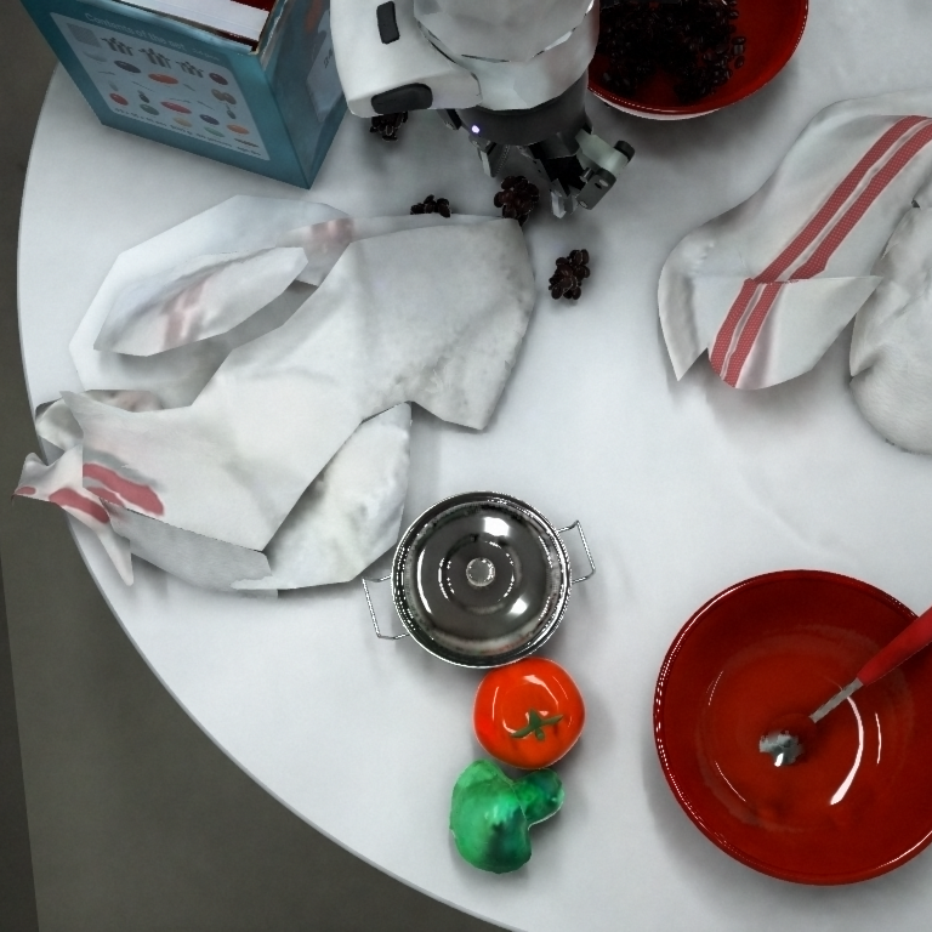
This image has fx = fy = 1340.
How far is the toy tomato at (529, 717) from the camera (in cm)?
70.6
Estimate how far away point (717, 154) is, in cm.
84.4
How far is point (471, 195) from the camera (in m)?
0.85
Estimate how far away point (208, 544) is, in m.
0.74
